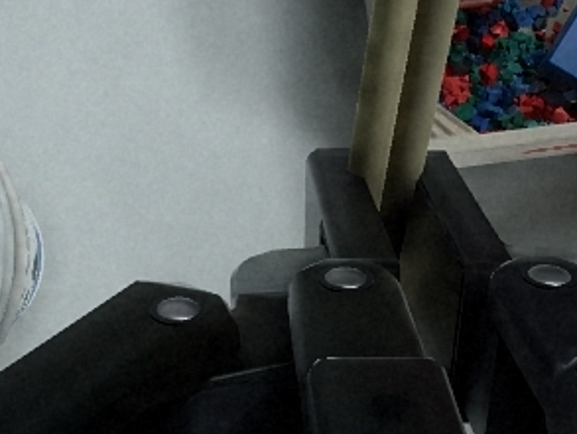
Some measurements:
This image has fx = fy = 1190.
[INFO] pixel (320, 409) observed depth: 3.9 inches
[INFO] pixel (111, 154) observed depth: 16.2 inches
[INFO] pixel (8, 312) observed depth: 11.5 inches
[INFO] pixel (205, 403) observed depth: 4.7 inches
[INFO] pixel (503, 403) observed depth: 5.2 inches
